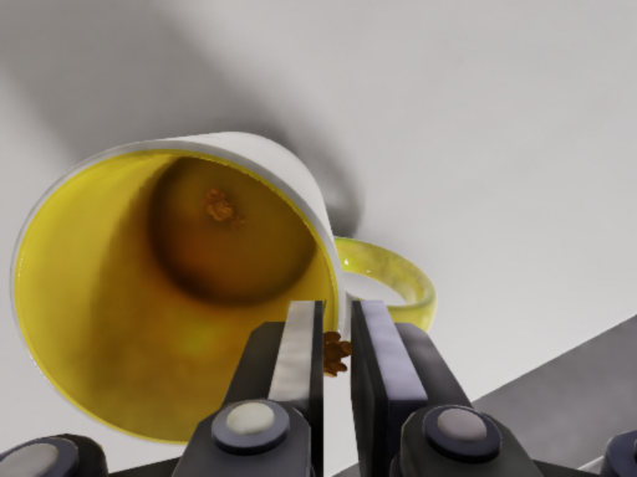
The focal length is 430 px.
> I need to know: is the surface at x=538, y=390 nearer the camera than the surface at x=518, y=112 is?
no
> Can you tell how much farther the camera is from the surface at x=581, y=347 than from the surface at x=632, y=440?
The surface at x=581, y=347 sits 0.391 meters further back.
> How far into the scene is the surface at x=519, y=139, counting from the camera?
Looks like 0.191 meters.
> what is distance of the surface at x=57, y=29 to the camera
About 0.173 meters.
